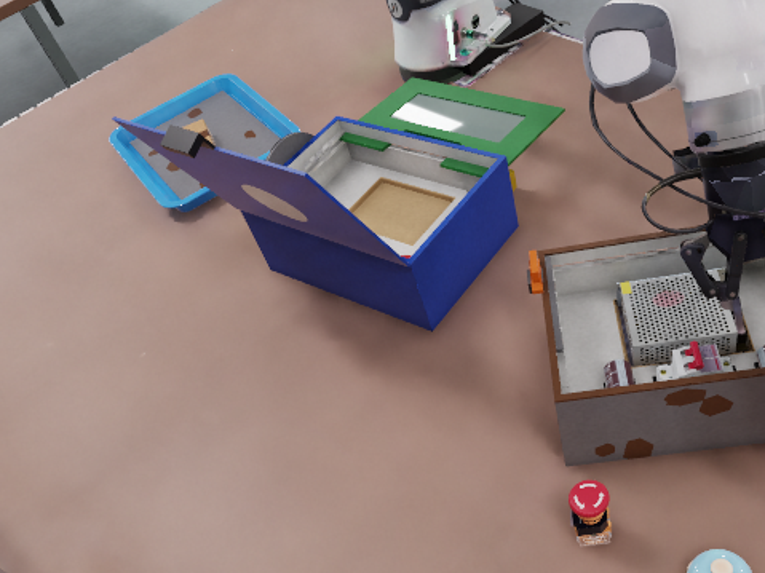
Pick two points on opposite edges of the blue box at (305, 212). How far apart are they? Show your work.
Actual size ≈ 23.3 cm
Endpoints: (290, 277), (326, 124)
Size in pixels = √((326 − 290)² + (277 − 124)²) = 157 px
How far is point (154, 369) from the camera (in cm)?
110.5
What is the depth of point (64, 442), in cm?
105.0
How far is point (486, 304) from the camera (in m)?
1.062
